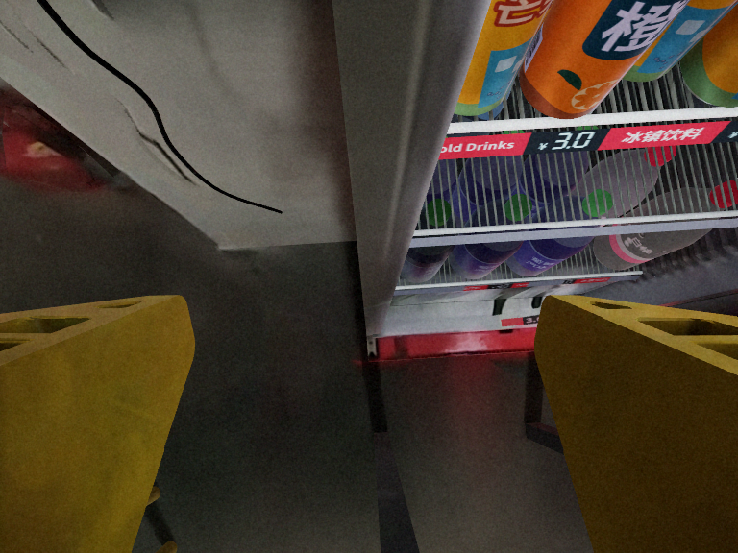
The surface at column 539, row 350 has a depth from the camera of 4 in.
Compared with the black cable at column 86, row 51, the surface at column 285, row 412 is farther from the lens by 45 in.
Between the surface at column 44, row 147 and the surface at column 540, row 41, the nearer to the camera turns out to be the surface at column 540, row 41.
Looking through the camera, the surface at column 418, row 412 is about 56 in away.
